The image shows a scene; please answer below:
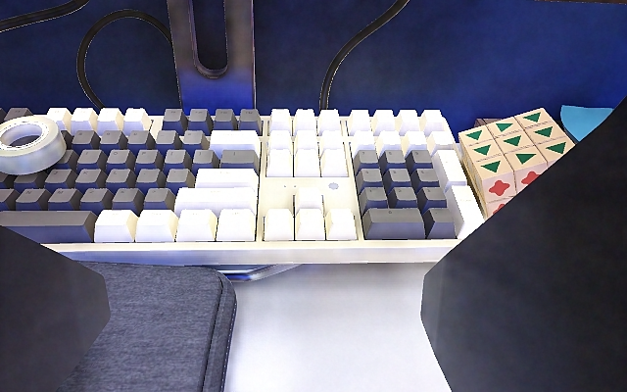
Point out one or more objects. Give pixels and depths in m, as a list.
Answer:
- white ring (17, 154): 0.283 m

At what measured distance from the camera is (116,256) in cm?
26.9

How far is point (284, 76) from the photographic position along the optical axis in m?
0.407

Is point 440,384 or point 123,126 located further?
point 123,126

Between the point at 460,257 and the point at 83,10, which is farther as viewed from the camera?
the point at 83,10

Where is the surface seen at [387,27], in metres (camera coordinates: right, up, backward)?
(0.062, 0.142, -0.384)

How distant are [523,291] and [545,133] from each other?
0.859 ft

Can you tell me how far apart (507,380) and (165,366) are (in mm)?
181

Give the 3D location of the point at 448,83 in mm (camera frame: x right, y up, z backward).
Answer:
(123, 102, -415)

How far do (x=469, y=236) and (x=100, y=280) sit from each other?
8.1 cm

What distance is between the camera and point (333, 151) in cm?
32.3

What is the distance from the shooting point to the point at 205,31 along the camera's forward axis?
382mm

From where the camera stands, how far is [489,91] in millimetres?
421

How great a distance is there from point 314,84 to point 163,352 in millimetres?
274

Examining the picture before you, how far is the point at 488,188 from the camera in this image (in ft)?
0.917

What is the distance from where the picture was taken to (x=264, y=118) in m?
0.365

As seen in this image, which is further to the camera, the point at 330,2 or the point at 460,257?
the point at 330,2

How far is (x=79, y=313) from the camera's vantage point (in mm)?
95
